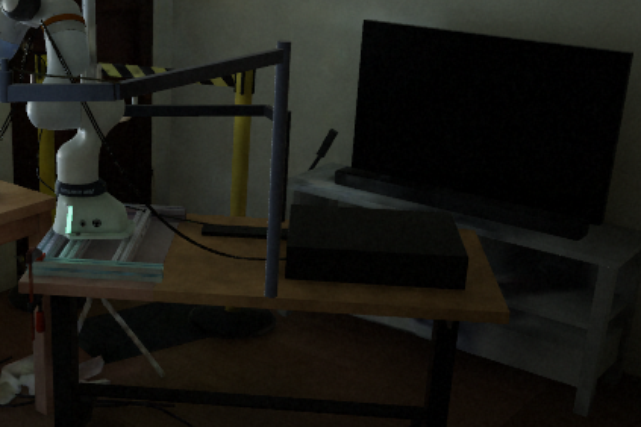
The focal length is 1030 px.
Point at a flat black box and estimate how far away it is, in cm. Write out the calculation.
Pixel: (368, 253)
Edges: (286, 241), (466, 251)
Span in the image = sqrt((466 - 286)^2 + (251 - 241)^2) = 180 px
Actual span: about 44.9 cm
Depth = focal length * actual span / span in the image = 1030 * 44.9 / 180 = 256.9 cm
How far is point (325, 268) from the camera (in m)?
2.603
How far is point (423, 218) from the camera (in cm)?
282.6
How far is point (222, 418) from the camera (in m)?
3.414
